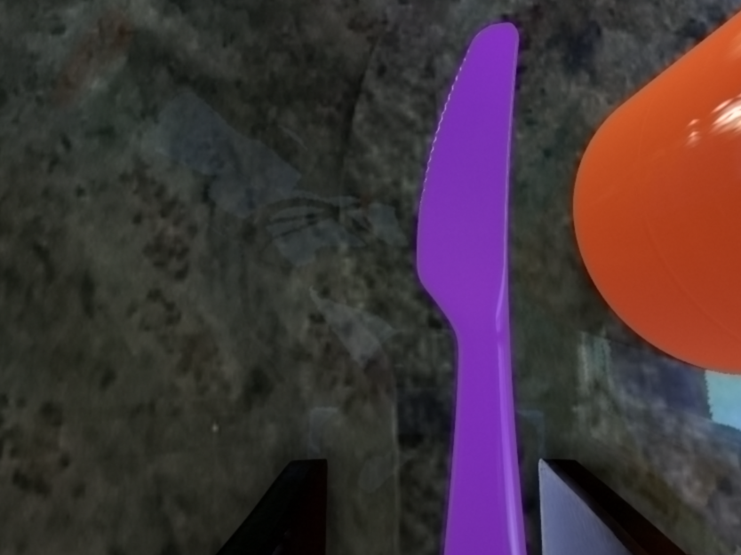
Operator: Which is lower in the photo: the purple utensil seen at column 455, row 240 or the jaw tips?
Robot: the jaw tips
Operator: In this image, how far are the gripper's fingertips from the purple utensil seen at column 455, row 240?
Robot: 58 mm
